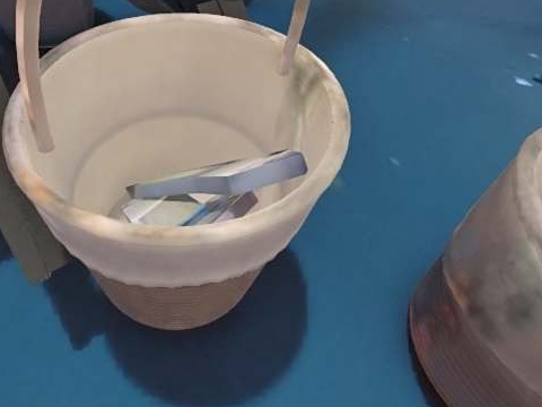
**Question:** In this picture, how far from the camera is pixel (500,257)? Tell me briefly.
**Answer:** Its depth is about 3.5 inches.

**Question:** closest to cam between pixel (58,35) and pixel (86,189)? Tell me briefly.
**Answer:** Pixel (86,189), I think.

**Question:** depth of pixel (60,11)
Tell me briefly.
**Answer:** Close to 6.7 inches.

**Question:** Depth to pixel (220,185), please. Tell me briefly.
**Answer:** It's about 3.4 inches away.

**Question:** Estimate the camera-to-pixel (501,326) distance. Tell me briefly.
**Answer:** I'd say 3.6 inches.

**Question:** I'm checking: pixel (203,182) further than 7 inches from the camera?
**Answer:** no

